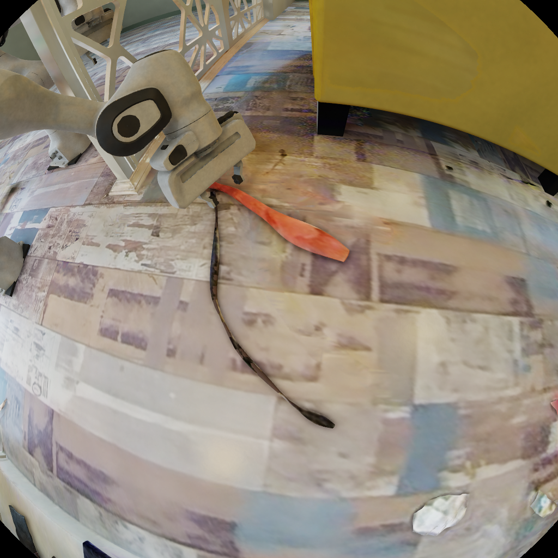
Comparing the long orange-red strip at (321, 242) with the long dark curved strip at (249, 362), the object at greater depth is the long orange-red strip.
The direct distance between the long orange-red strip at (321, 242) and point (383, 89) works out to 38cm.
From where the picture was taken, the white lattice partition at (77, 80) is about 27cm away.
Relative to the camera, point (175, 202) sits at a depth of 38cm.
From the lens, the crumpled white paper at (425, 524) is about 24cm away.
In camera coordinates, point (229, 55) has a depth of 86cm.
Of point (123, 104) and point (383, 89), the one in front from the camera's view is point (123, 104).
